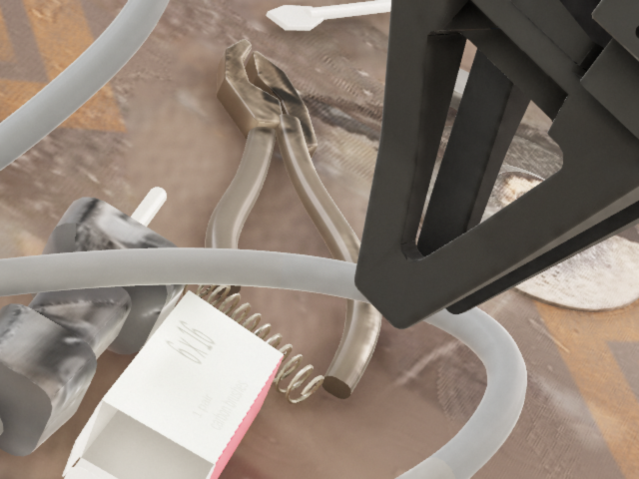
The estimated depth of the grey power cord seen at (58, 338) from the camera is 49 cm.
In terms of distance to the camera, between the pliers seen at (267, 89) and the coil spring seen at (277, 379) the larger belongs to the pliers.
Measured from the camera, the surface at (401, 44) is 41 cm away.
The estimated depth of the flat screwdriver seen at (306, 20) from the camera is 70 cm.
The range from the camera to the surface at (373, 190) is 43 cm.
